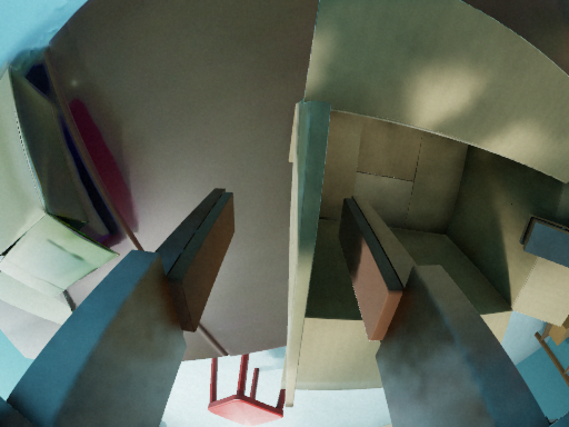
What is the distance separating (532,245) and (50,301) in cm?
53.7

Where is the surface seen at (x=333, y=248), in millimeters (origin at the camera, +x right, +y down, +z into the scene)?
(32, 22, 161)

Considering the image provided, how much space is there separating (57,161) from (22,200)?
0.050 m

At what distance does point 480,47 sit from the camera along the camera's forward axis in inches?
1.77

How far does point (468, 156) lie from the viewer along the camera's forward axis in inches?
6.59

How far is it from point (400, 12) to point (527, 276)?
154 millimetres

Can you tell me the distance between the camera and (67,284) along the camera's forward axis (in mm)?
217

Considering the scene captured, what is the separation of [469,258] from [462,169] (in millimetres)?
73

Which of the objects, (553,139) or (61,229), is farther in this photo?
(61,229)

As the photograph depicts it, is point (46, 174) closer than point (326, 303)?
No

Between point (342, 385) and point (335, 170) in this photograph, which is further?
point (335, 170)

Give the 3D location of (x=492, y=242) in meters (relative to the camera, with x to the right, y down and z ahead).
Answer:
(0.145, 0.021, 0.137)

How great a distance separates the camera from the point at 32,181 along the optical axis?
0.132m

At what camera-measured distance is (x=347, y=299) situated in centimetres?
11.7

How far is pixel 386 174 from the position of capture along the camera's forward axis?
18.6 centimetres

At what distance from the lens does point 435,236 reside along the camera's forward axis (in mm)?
195

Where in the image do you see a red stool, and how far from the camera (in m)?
(239, 405), 0.943 m

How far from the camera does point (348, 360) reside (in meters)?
0.107
